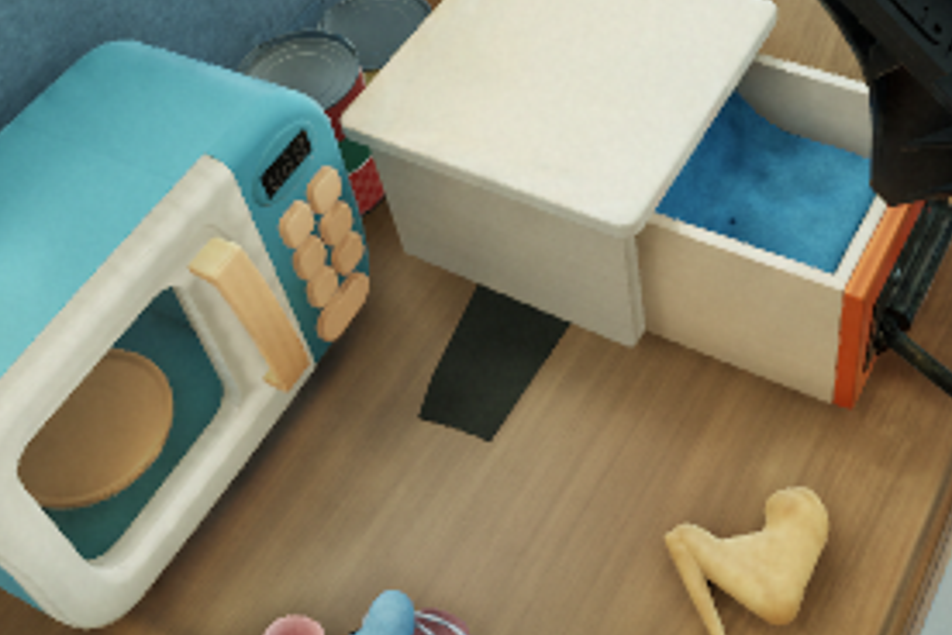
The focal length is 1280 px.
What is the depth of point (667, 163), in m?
0.535
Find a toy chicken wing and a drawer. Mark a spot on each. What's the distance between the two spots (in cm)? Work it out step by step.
Toy chicken wing: at (760, 581), depth ≈ 49.8 cm
Drawer: at (750, 315), depth ≈ 54.9 cm
Difference across the image ≈ 9.9 cm
Depth difference = 54.9 − 49.8 = 5.1 cm
Distance = √(difference across the image² + depth difference²) = √(9.9² + 5.1²) = 11.1 cm
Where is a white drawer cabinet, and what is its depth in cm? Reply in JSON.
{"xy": [563, 174], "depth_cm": 53.8}
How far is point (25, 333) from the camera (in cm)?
45.3
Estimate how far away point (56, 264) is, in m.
0.473
